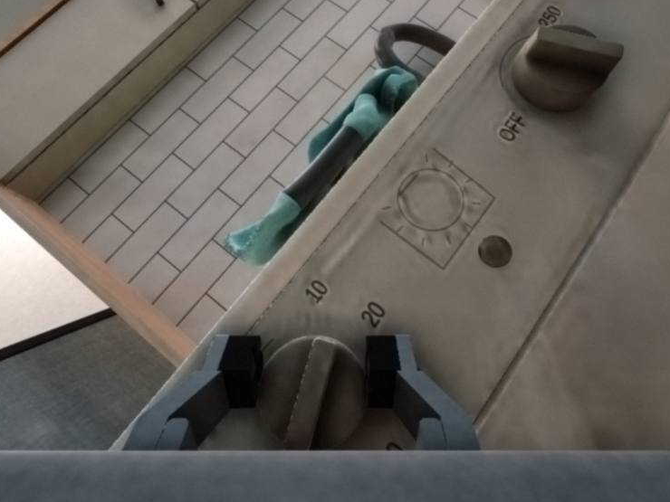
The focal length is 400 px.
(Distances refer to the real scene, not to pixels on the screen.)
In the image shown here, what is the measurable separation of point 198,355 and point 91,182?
1.318ft

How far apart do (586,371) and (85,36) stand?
56.0 centimetres

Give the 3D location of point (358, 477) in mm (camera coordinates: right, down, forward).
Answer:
(5, 47, 83)

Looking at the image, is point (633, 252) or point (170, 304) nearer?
point (633, 252)

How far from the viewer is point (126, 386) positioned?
0.47 m

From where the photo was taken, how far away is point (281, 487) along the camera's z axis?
82 mm

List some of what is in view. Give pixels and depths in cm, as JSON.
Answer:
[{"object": "cupboard", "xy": [90, 65], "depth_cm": 43.8}, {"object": "stove knob", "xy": [325, 372], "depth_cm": 12.5}]

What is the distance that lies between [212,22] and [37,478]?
53.7cm

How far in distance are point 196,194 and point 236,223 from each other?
0.195 ft

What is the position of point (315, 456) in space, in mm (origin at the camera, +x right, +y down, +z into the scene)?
(-4, 45, 88)

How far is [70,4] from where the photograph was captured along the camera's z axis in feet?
1.51

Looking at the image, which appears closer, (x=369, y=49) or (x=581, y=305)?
(x=581, y=305)

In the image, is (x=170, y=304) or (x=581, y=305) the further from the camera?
(x=170, y=304)

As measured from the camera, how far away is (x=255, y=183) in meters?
0.45

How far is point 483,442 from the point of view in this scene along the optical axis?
136 mm

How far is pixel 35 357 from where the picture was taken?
0.44 meters

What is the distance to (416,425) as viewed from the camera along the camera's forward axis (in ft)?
0.38

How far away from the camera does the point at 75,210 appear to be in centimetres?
44.9
